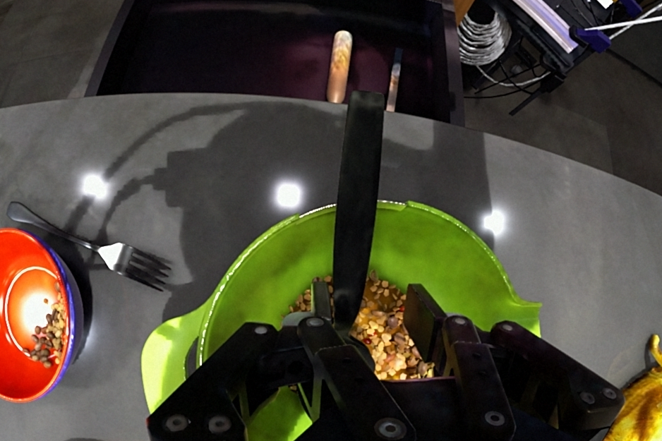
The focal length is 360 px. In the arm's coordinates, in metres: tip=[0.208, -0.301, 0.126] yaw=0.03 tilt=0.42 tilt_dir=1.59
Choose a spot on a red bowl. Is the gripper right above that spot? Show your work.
Red bowl: pixel (26, 274)
Spot straight below the gripper: (355, 299)
Gap right in the picture: about -0.278 m
Gap up in the picture: about 0.010 m
Picture right, in the arm's axes = (cos(yaw), sin(yaw)) = (cos(0.03), sin(0.03)) = (1.000, 0.030)
Picture up, in the arm's axes = (-sin(yaw), cos(yaw)) = (-0.030, 1.000)
Move = gap right * picture right + gap up * picture up = -0.278 * (1.000, 0.030) + 0.010 * (-0.030, 1.000) = (-0.278, 0.002) m
Target = tip + move = (0.208, -0.301) + (-0.278, 0.002) = (-0.070, -0.299) m
Distance to move = sqrt((-0.278)^2 + 0.002^2) = 0.278 m
Lined up (within 0.02 m)? 0.278 >= 0.02, so no
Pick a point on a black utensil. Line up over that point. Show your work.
Black utensil: pixel (356, 197)
Spot straight below the gripper: (355, 299)
Gap right in the picture: about -0.004 m
Gap up in the picture: about 0.052 m
Picture right, in the arm's axes = (cos(yaw), sin(yaw)) = (cos(0.03), sin(0.03)) = (1.000, 0.030)
Picture up, in the arm's axes = (-sin(yaw), cos(yaw)) = (-0.030, 1.000)
Move = gap right * picture right + gap up * picture up = -0.004 * (1.000, 0.030) + 0.052 * (-0.030, 1.000) = (-0.006, 0.052) m
Target = tip + move = (0.208, -0.301) + (-0.006, 0.052) = (0.202, -0.249) m
Distance to move = sqrt((-0.006)^2 + 0.052^2) = 0.052 m
Lined up before moving (within 0.02 m)? 0.052 >= 0.02, so no
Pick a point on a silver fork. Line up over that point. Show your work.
Silver fork: pixel (120, 260)
Spot straight below the gripper: (355, 299)
Gap right in the picture: about -0.179 m
Gap up in the picture: about 0.024 m
Picture right, in the arm's axes = (cos(yaw), sin(yaw)) = (cos(0.03), sin(0.03)) = (1.000, 0.030)
Picture up, in the arm's axes = (-sin(yaw), cos(yaw)) = (-0.030, 1.000)
Move = gap right * picture right + gap up * picture up = -0.179 * (1.000, 0.030) + 0.024 * (-0.030, 1.000) = (-0.180, 0.019) m
Target = tip + move = (0.208, -0.301) + (-0.180, 0.019) = (0.028, -0.282) m
Distance to move = sqrt((-0.180)^2 + 0.019^2) = 0.181 m
Lined up before moving (within 0.02 m)? 0.181 >= 0.02, so no
